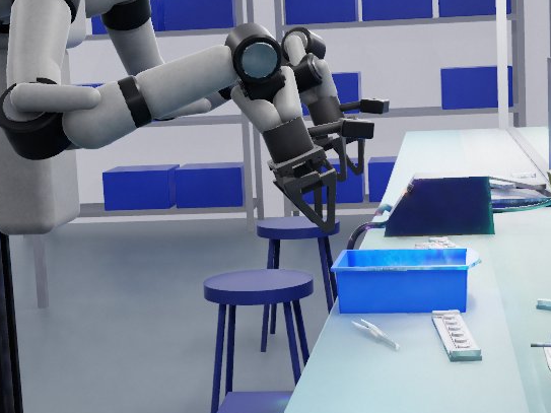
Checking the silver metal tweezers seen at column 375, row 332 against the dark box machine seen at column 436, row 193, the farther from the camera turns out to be the dark box machine.
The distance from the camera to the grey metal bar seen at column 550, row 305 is 1.67 meters.
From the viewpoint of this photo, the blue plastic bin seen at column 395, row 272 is 1.69 meters away.
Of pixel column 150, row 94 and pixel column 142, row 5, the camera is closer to pixel column 150, row 94.
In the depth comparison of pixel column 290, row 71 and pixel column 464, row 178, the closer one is pixel column 290, row 71.
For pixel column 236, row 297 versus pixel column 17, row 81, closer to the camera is pixel column 17, row 81.
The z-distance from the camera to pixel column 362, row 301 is 1.71 meters.
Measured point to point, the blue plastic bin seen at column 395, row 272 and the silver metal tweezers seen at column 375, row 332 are 0.16 meters apart.
